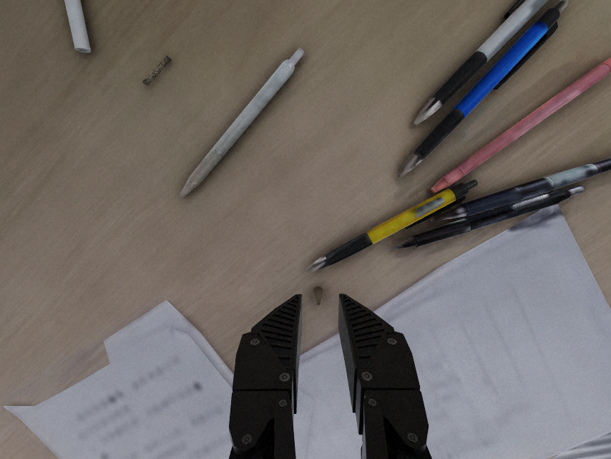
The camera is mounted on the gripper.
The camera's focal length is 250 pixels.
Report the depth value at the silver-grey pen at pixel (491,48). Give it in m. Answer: 0.159
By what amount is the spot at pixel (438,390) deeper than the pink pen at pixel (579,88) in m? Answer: 0.073
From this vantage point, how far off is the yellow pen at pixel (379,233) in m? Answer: 0.193
